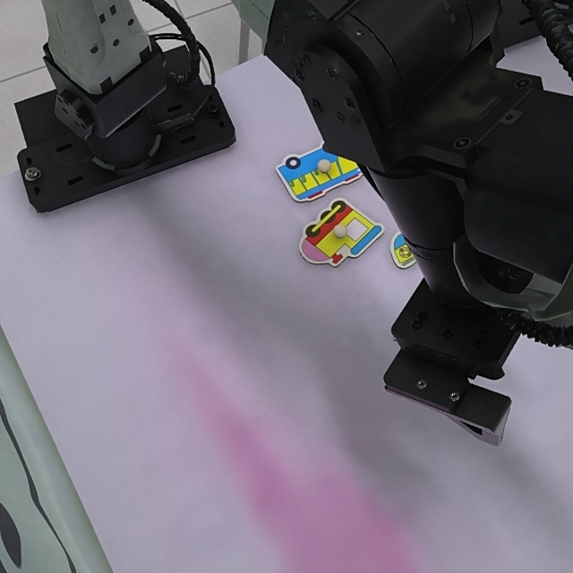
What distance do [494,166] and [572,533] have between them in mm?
390

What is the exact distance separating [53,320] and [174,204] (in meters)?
0.15

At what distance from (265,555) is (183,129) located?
389mm

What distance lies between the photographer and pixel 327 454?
24.56 inches

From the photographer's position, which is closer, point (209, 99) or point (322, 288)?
point (322, 288)

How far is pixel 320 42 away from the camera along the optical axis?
0.30m

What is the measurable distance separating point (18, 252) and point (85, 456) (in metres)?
0.21

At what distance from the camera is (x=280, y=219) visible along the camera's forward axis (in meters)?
0.72

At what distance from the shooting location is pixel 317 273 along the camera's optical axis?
692 millimetres

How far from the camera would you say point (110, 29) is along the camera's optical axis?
550 millimetres

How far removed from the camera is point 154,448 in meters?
0.63

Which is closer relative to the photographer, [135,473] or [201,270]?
[135,473]

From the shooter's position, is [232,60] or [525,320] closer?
[525,320]

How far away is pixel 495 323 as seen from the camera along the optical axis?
399 mm

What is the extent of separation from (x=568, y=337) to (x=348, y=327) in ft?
1.05

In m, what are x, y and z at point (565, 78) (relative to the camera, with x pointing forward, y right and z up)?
(0.765, 0.270, 0.202)

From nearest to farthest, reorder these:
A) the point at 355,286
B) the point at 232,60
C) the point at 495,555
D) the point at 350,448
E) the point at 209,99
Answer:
1. the point at 495,555
2. the point at 350,448
3. the point at 355,286
4. the point at 209,99
5. the point at 232,60

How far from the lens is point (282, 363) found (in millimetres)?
659

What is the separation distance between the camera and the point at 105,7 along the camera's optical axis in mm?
531

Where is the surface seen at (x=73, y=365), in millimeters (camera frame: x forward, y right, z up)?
(669, -180, -67)

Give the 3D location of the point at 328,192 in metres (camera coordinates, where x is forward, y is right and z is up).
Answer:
(0.727, 0.038, 0.086)

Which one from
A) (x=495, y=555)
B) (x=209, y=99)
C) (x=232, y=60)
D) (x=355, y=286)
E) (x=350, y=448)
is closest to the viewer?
(x=495, y=555)

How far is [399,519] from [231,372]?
179 mm
